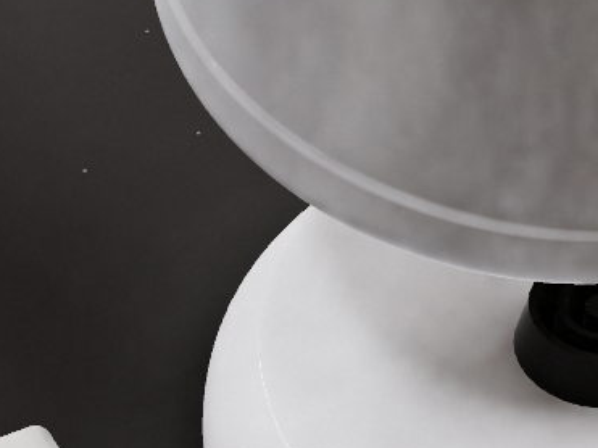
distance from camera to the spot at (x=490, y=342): 55 centimeters.
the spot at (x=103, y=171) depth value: 61 centimeters.
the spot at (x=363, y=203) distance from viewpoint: 49 centimeters.
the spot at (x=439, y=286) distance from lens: 56 centimeters.
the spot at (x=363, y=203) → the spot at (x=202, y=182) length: 12 centimeters.
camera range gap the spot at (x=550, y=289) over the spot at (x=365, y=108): 7 centimeters.
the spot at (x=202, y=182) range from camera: 61 centimeters.
